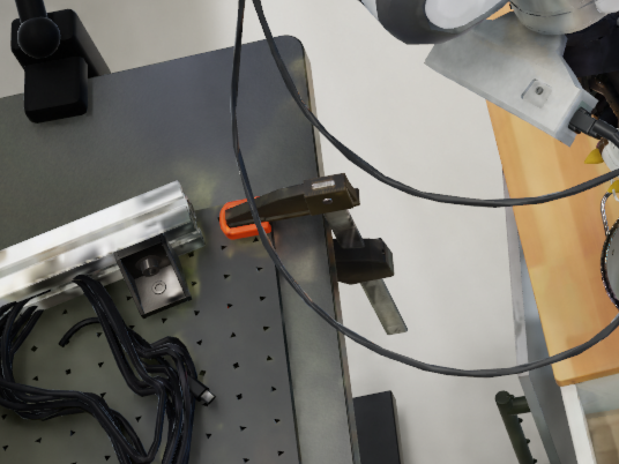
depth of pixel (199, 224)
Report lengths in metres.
Approx. 1.48 metres.
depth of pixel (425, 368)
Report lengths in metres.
Approx. 1.27 metres.
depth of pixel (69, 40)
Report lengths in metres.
Approx. 1.56 metres.
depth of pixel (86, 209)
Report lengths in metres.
Approx. 1.52 metres.
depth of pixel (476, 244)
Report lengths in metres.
Approx. 2.24 metres.
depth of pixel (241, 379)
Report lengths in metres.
Approx. 1.40 metres.
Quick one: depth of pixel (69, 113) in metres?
Approx. 1.56 metres.
